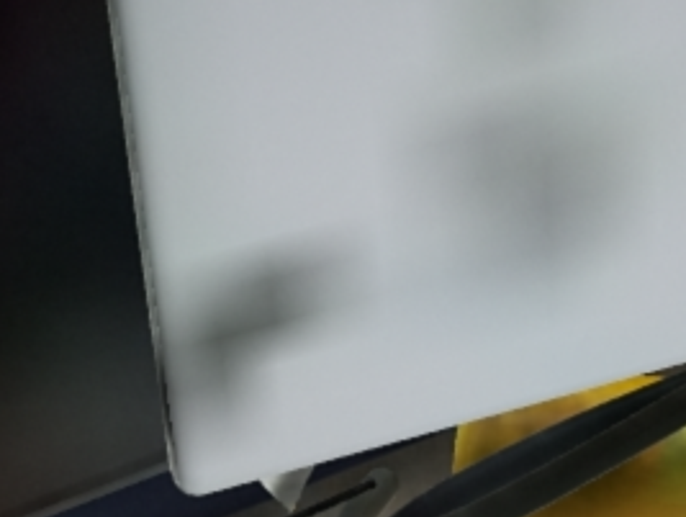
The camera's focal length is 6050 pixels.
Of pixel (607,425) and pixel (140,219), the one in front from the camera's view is pixel (140,219).
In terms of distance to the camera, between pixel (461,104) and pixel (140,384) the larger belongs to pixel (140,384).
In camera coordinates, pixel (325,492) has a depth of 37.2 in.
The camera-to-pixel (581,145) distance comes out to 27.1 in.
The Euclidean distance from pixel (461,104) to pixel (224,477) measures 2.4 in.
